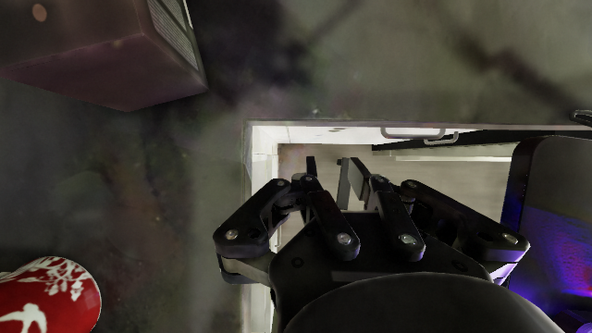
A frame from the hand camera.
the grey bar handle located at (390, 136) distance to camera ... 31.7cm.
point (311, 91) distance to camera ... 18.6cm.
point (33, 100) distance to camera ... 18.2cm.
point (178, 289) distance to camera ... 19.5cm.
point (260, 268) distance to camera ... 7.8cm.
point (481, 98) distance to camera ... 18.9cm.
